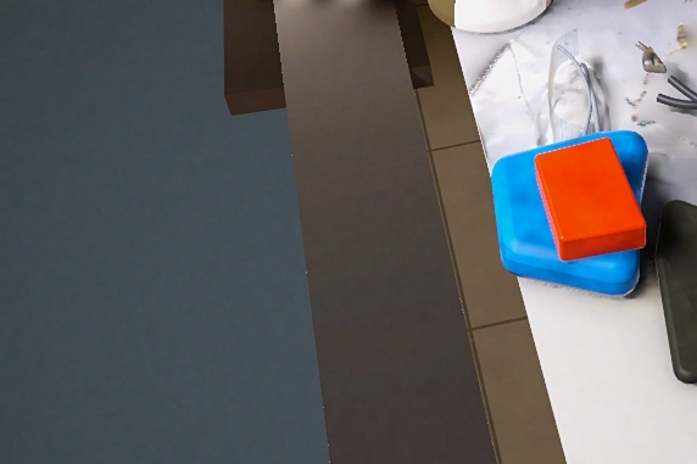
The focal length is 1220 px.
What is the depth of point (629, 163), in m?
1.00
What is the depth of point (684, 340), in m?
0.92
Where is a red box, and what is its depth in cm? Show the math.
Position in the image: (572, 203)
Edges: (547, 213), (632, 188)
Apparent size = √((632 − 547)² + (213 − 188)²) = 89 px
True size ≈ 6.9 cm
Depth = focal length × true size / apparent size = 1220 × 6.9 / 89 = 94.6 cm
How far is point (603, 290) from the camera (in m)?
0.95
